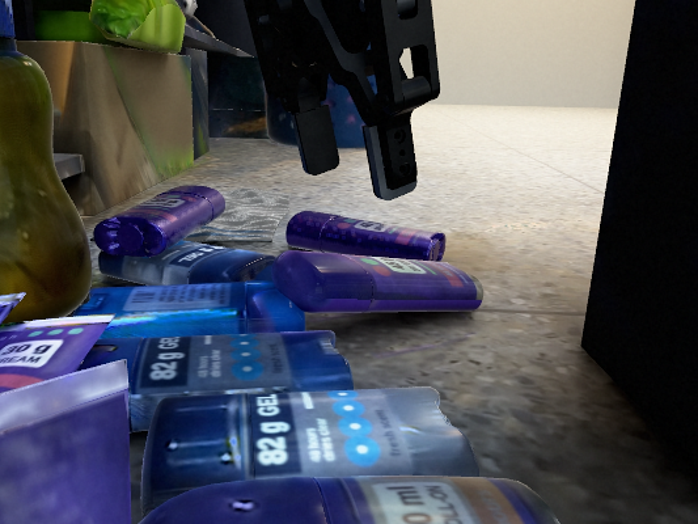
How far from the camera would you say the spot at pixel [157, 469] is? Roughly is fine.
approximately 18 cm
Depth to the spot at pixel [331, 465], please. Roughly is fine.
approximately 19 cm
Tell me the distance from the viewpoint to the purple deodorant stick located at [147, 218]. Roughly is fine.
approximately 38 cm
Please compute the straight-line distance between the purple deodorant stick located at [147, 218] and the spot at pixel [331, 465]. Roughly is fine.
approximately 25 cm
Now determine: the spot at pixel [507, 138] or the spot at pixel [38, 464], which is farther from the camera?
the spot at pixel [507, 138]
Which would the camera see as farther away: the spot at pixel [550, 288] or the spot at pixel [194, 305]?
the spot at pixel [550, 288]
